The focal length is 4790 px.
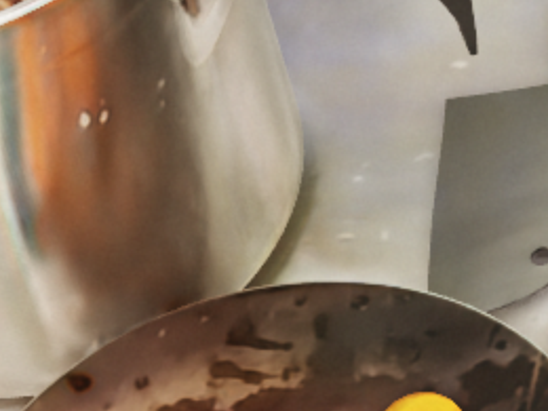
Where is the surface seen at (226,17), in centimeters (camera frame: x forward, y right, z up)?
(250.2, -2.5, 9.8)

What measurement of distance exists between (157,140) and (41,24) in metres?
0.132

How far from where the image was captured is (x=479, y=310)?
2.509 m

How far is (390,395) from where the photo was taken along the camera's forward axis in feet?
8.146

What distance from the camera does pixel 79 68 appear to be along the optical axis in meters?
2.414

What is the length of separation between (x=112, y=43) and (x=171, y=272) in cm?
17.8

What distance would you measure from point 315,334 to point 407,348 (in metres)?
0.053

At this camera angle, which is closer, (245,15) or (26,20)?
(26,20)

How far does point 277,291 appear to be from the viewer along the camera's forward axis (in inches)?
100.29

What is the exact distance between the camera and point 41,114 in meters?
2.424

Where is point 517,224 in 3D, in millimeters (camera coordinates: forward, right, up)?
(2585, 131, -10)

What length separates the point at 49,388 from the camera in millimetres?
2536

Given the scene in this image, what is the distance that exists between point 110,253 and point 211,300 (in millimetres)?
69

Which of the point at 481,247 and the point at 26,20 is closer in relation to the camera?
the point at 26,20

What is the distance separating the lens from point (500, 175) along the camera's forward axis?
2.611 m

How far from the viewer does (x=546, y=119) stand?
262.8 centimetres

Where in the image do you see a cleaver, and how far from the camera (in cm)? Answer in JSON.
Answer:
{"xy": [502, 213], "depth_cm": 259.3}
